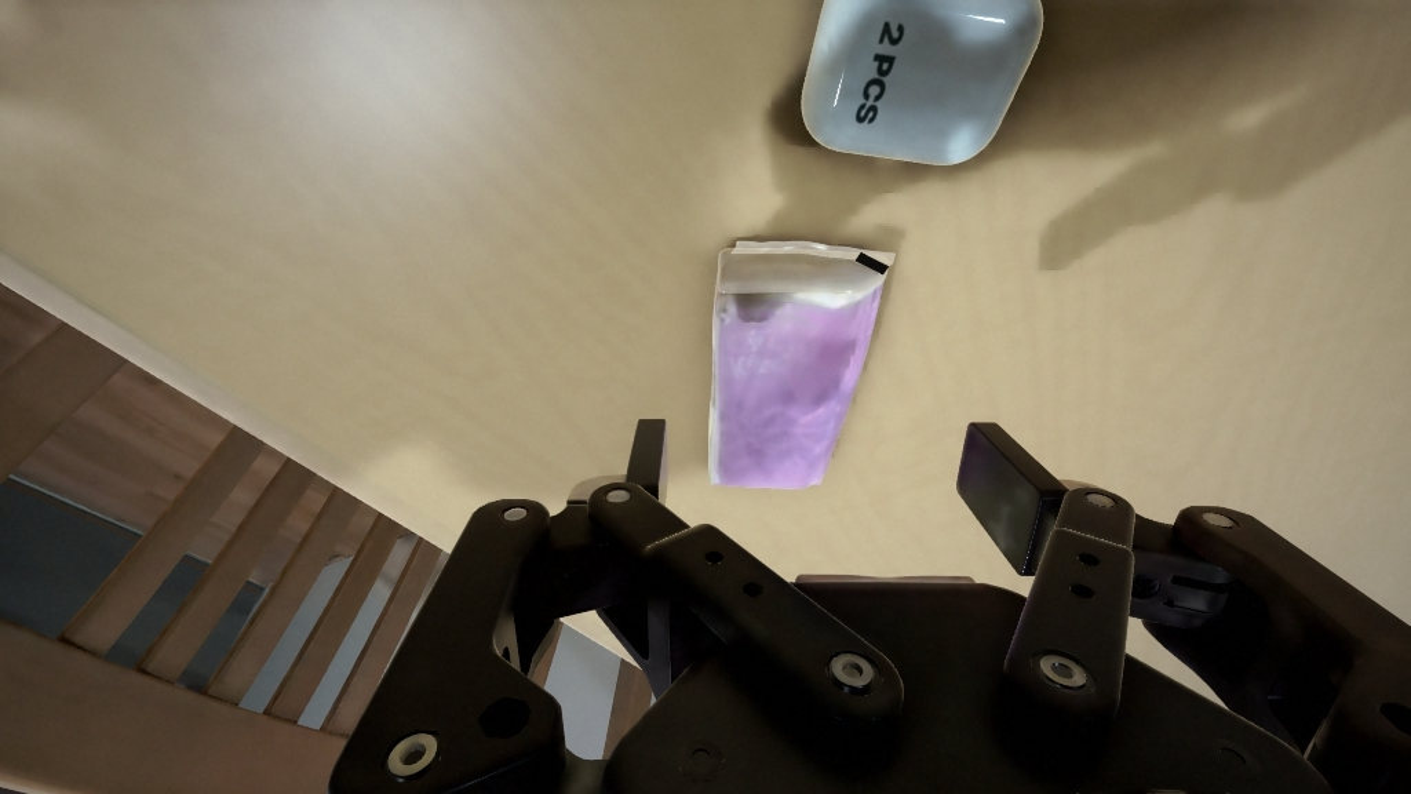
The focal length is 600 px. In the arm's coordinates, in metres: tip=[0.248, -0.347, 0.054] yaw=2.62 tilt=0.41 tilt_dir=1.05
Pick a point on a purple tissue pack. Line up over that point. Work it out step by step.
Purple tissue pack: pixel (776, 418)
Going straight down, the gripper lands at: (792, 341)
Offset right in the picture: about -0.001 m
Offset up in the picture: about -0.039 m
Picture right, in the arm's axes = (cos(yaw), sin(yaw)) = (cos(2.62), sin(2.62)) = (-0.867, 0.498)
Picture up, in the arm's axes = (-sin(yaw), cos(yaw)) = (-0.498, -0.867)
Move = offset right * picture right + offset up * picture up = -0.001 * (-0.867, 0.498) + (-0.039) * (-0.498, -0.867) = (0.020, 0.033) m
New position = tip + move = (0.248, -0.347) + (0.020, 0.033) = (0.268, -0.314) m
Distance to move = sqrt(0.020^2 + 0.033^2) = 0.039 m
Lined up before moving (within 0.02 m)? 0.039 >= 0.02, so no
